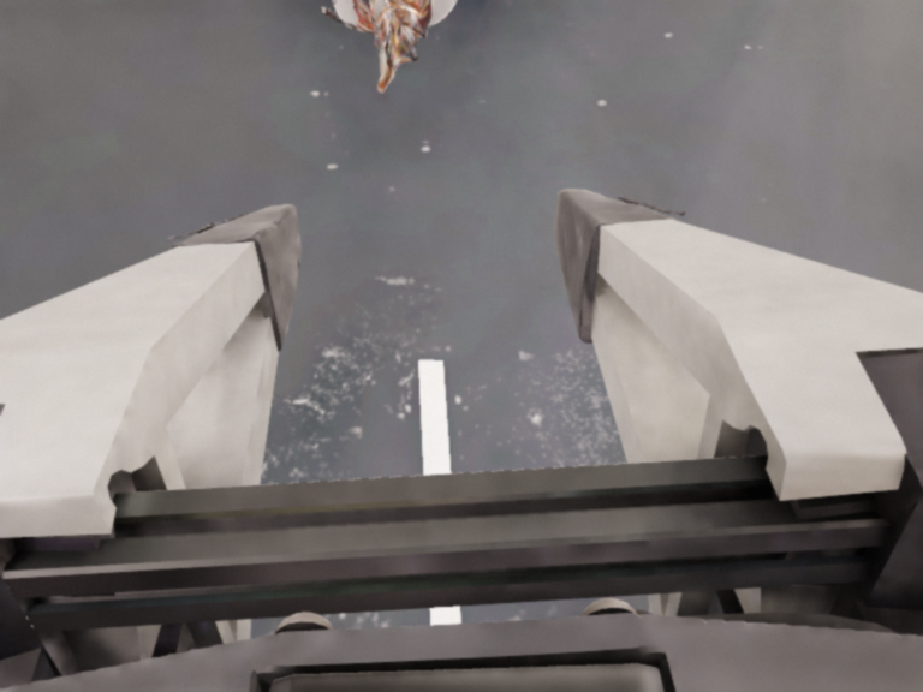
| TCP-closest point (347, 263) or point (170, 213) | point (347, 263) |
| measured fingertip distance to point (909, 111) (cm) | 34 |
